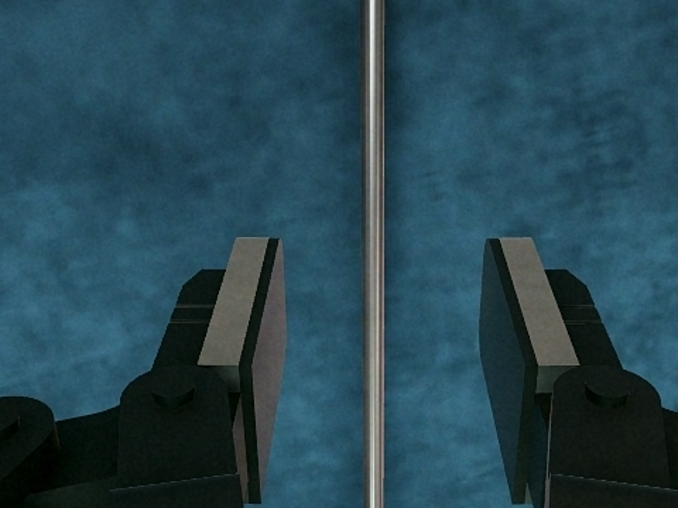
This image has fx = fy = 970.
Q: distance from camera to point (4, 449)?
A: 4.0 inches
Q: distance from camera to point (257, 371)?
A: 4.8 inches
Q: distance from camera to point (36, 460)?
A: 4.0 inches
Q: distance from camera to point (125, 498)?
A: 3.5 inches
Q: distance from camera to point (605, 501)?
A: 3.4 inches
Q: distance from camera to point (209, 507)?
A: 3.4 inches
